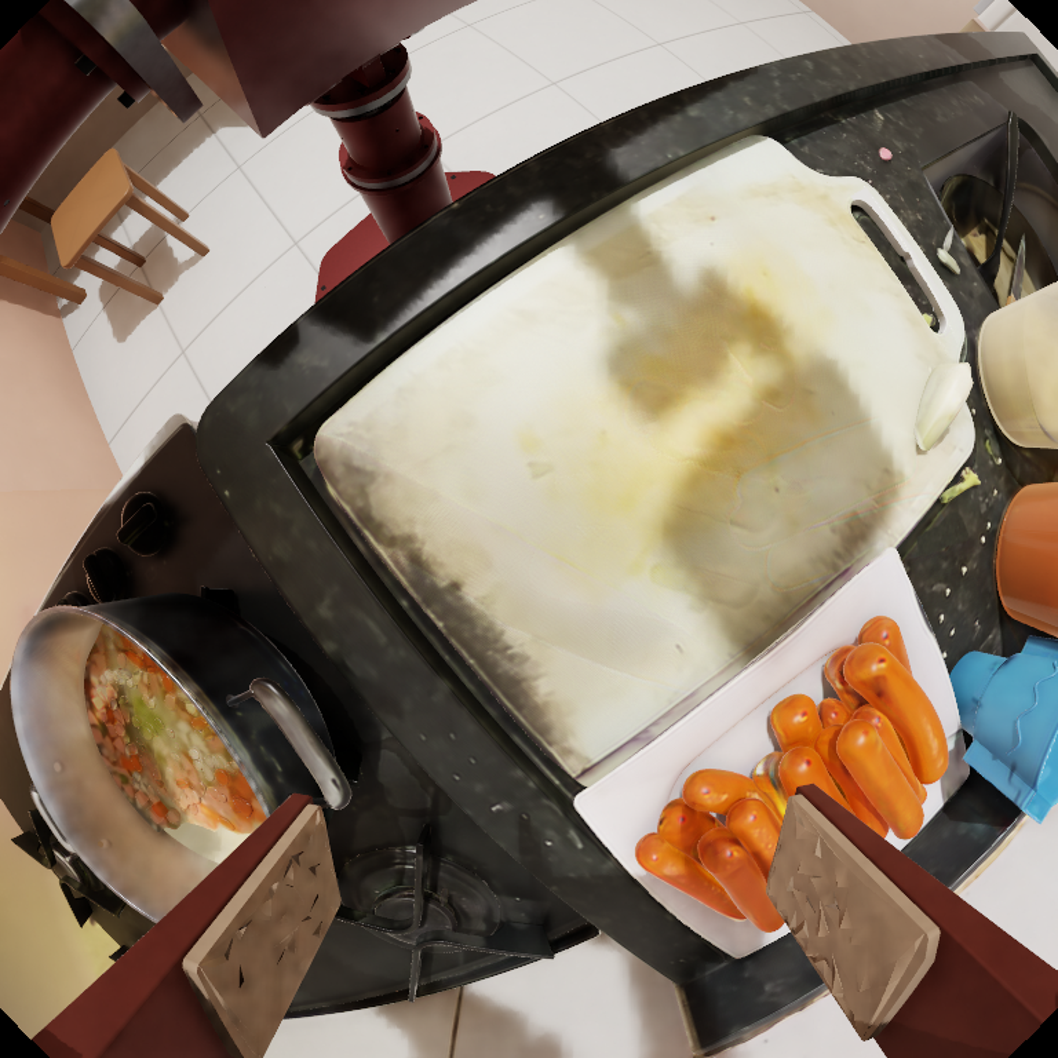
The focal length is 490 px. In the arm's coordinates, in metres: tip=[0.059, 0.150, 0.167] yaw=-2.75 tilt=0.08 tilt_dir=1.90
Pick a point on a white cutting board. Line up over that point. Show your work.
White cutting board: at (726, 464)
Where the gripper would land: (540, 614)
Offset right in the picture ≈ 0.092 m
Offset up in the picture ≈ 0.074 m
Picture right, in the arm's axes = (cos(yaw), sin(yaw)) = (cos(-2.75), sin(-2.75)) = (-0.924, -0.382)
Picture up, in the arm's axes = (-sin(yaw), cos(yaw)) = (0.382, -0.924)
Move = offset right * picture right + offset up * picture up = 0.092 * (-0.924, -0.382) + 0.074 * (0.382, -0.924) = (-0.057, -0.104) m
New position = tip + move = (0.059, 0.150) + (-0.057, -0.104) = (0.002, 0.046) m
Distance to move = sqrt((-0.057)^2 + (-0.104)^2) = 0.119 m
Lined up already (within 0.02 m)? 0.119 >= 0.02, so no
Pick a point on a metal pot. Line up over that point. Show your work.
Metal pot: at (277, 744)
Where the gripper would land: (540, 614)
Offset right in the picture ≈ -0.146 m
Offset up in the picture ≈ -0.078 m
Picture right, in the arm's axes = (cos(yaw), sin(yaw)) = (cos(-2.75), sin(-2.75)) = (-0.924, -0.382)
Picture up, in the arm's axes = (-sin(yaw), cos(yaw)) = (0.382, -0.924)
Move = offset right * picture right + offset up * picture up = -0.146 * (-0.924, -0.382) + (-0.078) * (0.382, -0.924) = (0.105, 0.128) m
New position = tip + move = (0.059, 0.150) + (0.105, 0.128) = (0.164, 0.278) m
Distance to move = sqrt(0.105^2 + 0.128^2) = 0.166 m
Lined up already (within 0.02 m)? 0.166 >= 0.02, so no
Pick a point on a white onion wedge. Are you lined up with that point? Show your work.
White onion wedge: at (941, 402)
Where the gripper would land: (540, 614)
Offset right in the picture ≈ 0.240 m
Offset up in the picture ≈ 0.118 m
Picture right, in the arm's axes = (cos(yaw), sin(yaw)) = (cos(-2.75), sin(-2.75)) = (-0.924, -0.382)
Picture up, in the arm's axes = (-sin(yaw), cos(yaw)) = (0.382, -0.924)
Move = offset right * picture right + offset up * picture up = 0.240 * (-0.924, -0.382) + 0.118 * (0.382, -0.924) = (-0.177, -0.201) m
New position = tip + move = (0.059, 0.150) + (-0.177, -0.201) = (-0.118, -0.051) m
Distance to move = sqrt((-0.177)^2 + (-0.201)^2) = 0.268 m
Lined up (within 0.02 m)? 0.268 >= 0.02, so no
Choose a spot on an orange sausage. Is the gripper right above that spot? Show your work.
Orange sausage: at (900, 810)
Where the gripper would land: (540, 614)
Offset right in the picture ≈ 0.201 m
Offset up in the picture ≈ -0.110 m
Picture right, in the arm's axes = (cos(yaw), sin(yaw)) = (cos(-2.75), sin(-2.75)) = (-0.924, -0.382)
Picture up, in the arm's axes = (-sin(yaw), cos(yaw)) = (0.382, -0.924)
Move = offset right * picture right + offset up * picture up = 0.201 * (-0.924, -0.382) + (-0.110) * (0.382, -0.924) = (-0.228, 0.025) m
New position = tip + move = (0.059, 0.150) + (-0.228, 0.025) = (-0.169, 0.175) m
Distance to move = sqrt((-0.228)^2 + 0.025^2) = 0.229 m
Lined up (within 0.02 m)? 0.229 >= 0.02, so no
